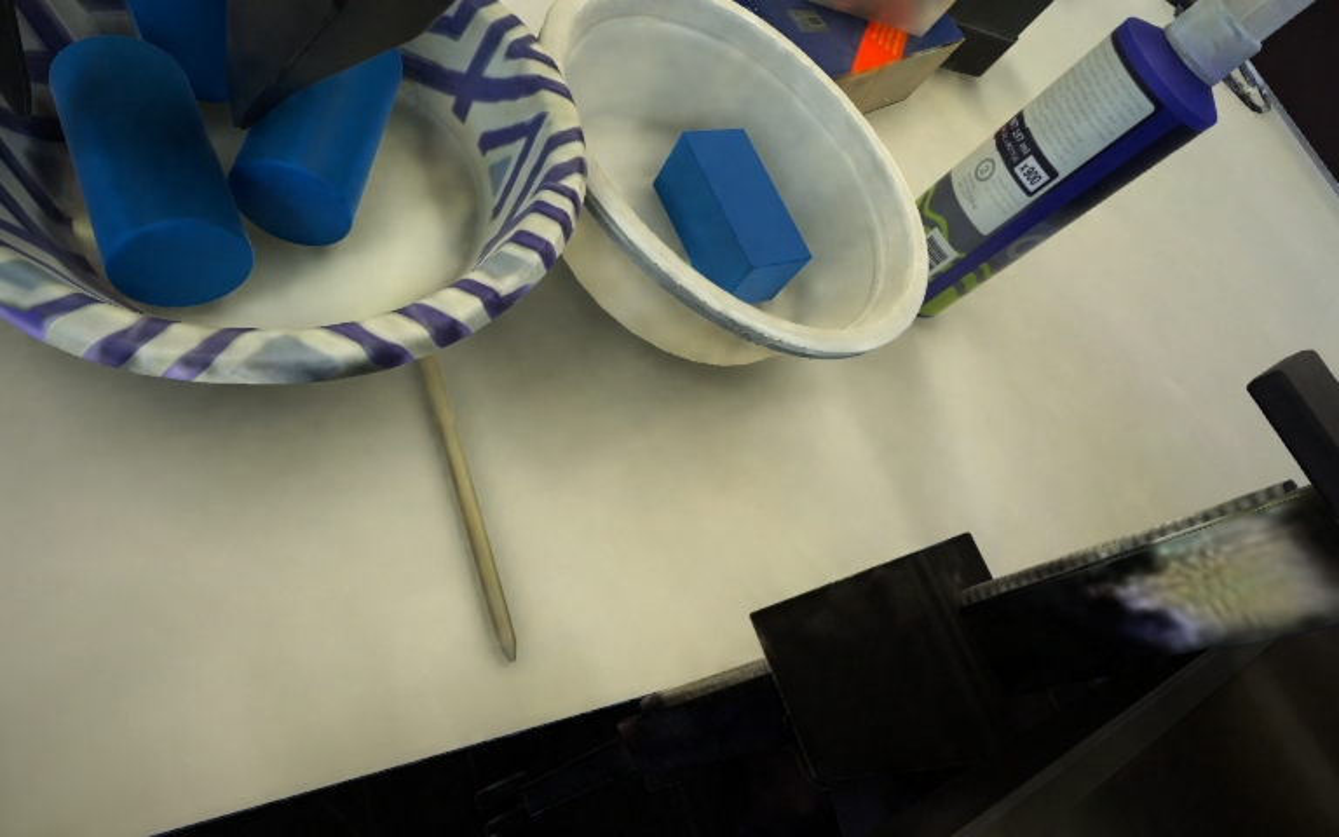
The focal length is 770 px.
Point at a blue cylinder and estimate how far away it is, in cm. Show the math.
Pixel: (143, 204)
Endpoints: (95, 36), (195, 304)
Span in pixels = √((195 − 95)² + (304 − 36)²) = 286 px
True span ≈ 6.6 cm
Distance = focal length × true span / span in pixels = 770 × 6.6 / 286 = 17.8 cm
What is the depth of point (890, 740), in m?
0.141
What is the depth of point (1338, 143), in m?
1.140
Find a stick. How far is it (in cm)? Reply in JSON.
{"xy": [483, 558], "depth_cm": 20.4}
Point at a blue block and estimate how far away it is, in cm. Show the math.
Pixel: (757, 241)
Endpoints: (683, 132), (772, 298)
Span in pixels = √((772 − 683)² + (298 − 132)²) = 188 px
True span ≈ 7.0 cm
Distance = focal length × true span / span in pixels = 770 × 7.0 / 188 = 28.7 cm
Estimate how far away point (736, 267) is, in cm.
27.6
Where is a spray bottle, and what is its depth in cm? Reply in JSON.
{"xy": [1130, 75], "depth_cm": 27.4}
